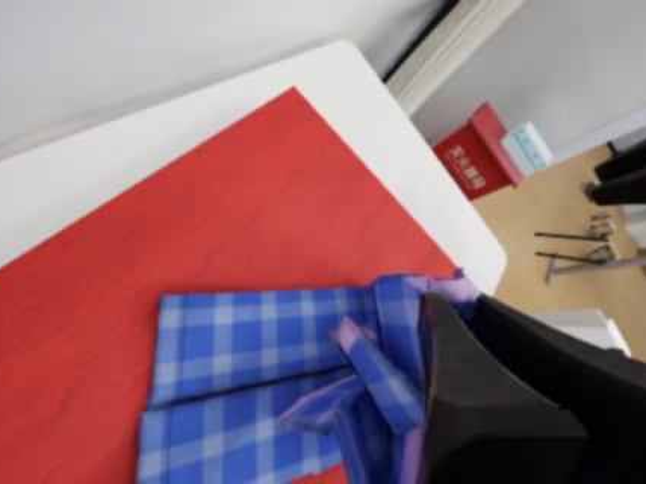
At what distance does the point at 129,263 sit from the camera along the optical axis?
0.754ft

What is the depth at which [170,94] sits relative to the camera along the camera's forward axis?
0.38 meters

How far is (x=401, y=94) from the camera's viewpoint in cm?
105.3

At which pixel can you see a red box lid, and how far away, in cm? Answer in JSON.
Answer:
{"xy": [486, 126], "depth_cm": 105.0}

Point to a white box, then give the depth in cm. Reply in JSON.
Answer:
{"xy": [527, 136], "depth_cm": 99.0}

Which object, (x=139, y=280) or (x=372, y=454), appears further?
(x=139, y=280)

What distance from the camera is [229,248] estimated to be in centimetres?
26.5

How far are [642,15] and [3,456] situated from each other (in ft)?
5.31

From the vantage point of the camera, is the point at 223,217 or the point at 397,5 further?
the point at 397,5

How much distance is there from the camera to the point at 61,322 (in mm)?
205

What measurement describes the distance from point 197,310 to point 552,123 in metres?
1.52

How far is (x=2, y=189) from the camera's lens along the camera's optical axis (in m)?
0.27

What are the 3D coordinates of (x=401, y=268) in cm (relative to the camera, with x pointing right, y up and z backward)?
(10.7, -3.5, -35.2)

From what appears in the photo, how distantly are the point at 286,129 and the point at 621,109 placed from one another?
1.38m

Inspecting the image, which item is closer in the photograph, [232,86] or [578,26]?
[232,86]

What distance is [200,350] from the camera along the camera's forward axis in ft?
0.74

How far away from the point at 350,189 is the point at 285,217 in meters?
0.10

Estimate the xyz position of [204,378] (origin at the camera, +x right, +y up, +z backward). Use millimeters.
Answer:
(-94, -111, -223)

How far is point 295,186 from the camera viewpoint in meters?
0.31
